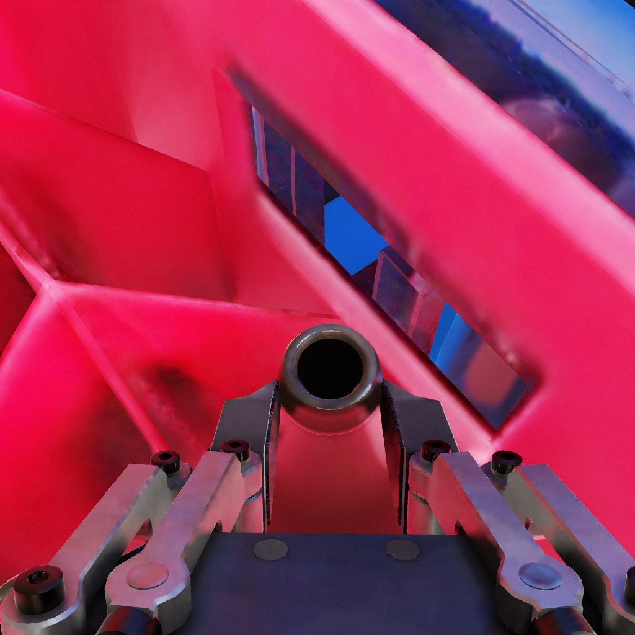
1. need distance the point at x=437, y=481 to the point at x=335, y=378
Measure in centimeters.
8.1 centimeters.
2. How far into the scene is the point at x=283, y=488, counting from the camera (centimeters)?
24.5 centimeters.
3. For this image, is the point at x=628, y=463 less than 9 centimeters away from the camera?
No.
